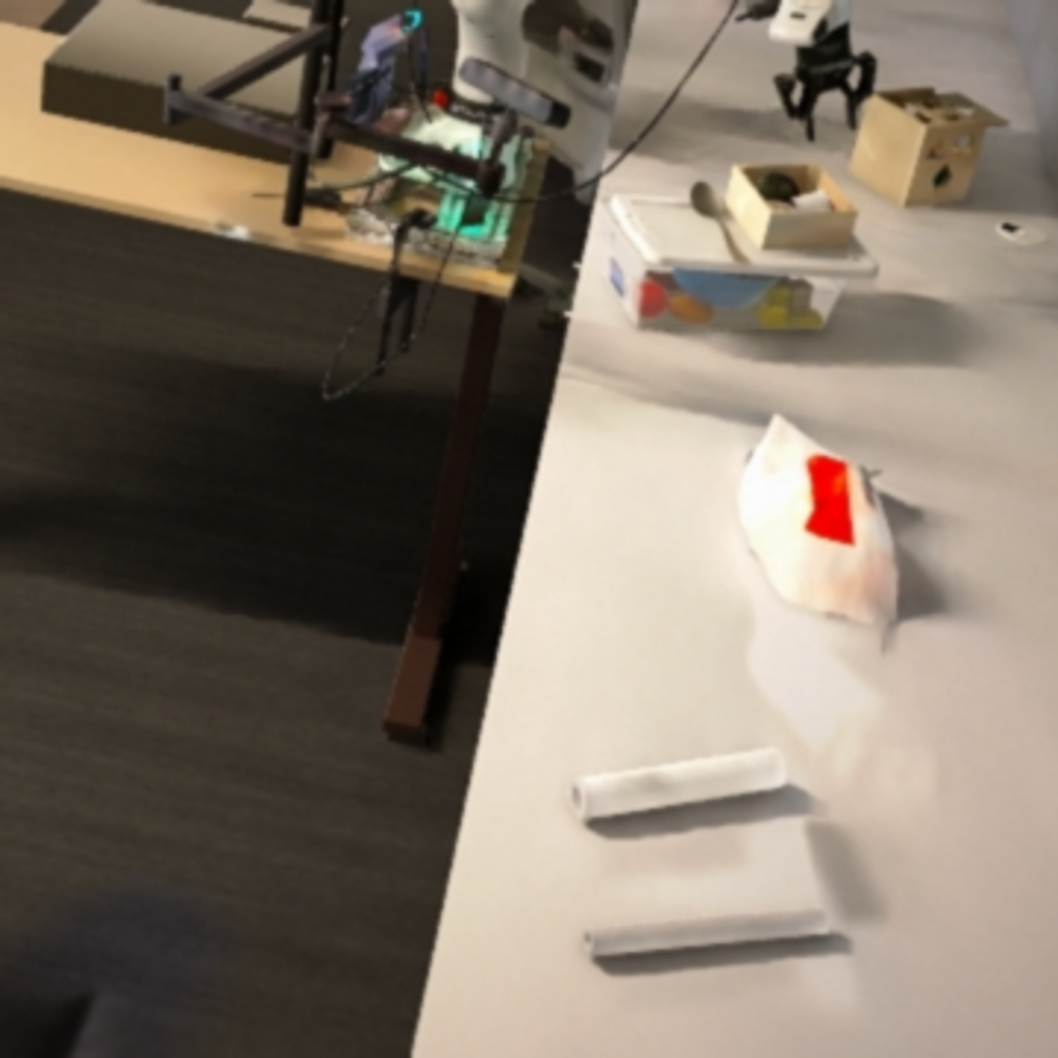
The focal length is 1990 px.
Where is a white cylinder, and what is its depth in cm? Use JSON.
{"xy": [598, 792], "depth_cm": 182.7}
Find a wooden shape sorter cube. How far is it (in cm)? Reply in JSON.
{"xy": [906, 166], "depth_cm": 317.7}
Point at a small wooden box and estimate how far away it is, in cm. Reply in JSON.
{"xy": [792, 227], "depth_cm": 267.5}
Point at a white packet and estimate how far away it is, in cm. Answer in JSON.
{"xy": [818, 527], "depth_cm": 221.1}
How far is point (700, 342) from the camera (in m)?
2.691
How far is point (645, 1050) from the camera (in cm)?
161.8
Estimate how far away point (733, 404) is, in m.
2.560
